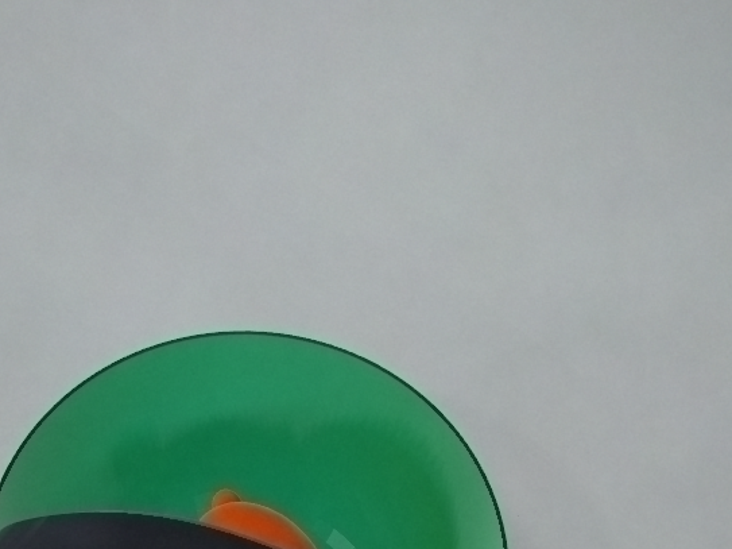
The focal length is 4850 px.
distance the point at (337, 201) and the point at (258, 92)
Use centimetres.
Around 5 centimetres, point to point.

how far apart the point at (708, 314) and the point at (432, 45)
Use centimetres.
~13 centimetres

How far off is the point at (720, 536) from the point at (173, 108) (centimetres)?
Somewhere around 22 centimetres.

From this vantage point, how far off is the point at (708, 314) (centimetres)?
That's 151 centimetres.

Depth estimate for the point at (432, 45), please. Use centimetres.
It's roughly 155 centimetres from the lens.

Tell me how far into the scene the point at (720, 536) sits, measured from the camera. Use centimetres.
The depth is 148 centimetres.

